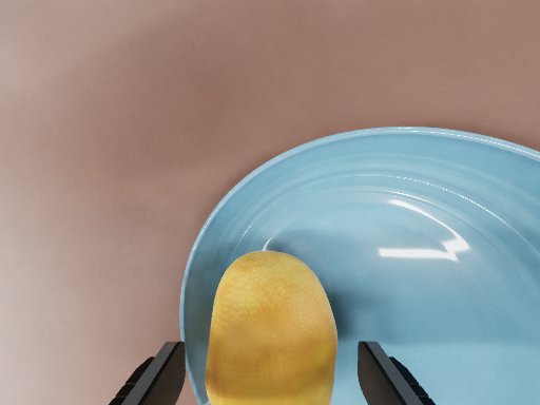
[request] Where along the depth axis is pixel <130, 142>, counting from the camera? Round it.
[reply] About 6 inches.
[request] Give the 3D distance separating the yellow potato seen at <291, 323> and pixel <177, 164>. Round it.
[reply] About 5 inches.
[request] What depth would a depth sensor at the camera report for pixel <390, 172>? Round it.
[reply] About 3 inches.
